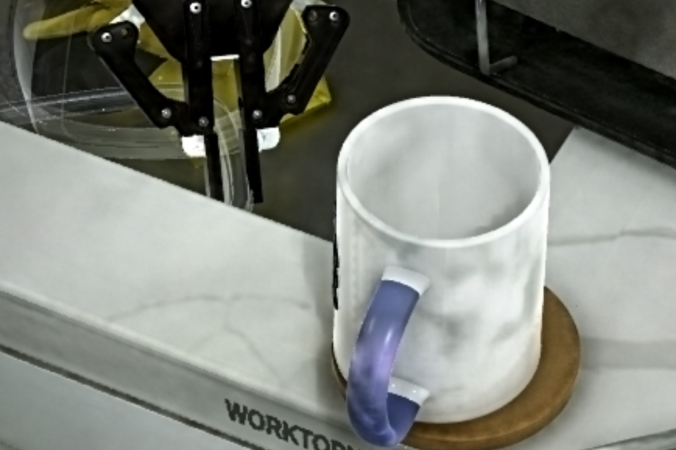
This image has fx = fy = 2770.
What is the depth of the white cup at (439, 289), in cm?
105.0
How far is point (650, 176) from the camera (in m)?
1.172
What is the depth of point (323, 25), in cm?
139.0
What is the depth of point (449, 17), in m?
1.234
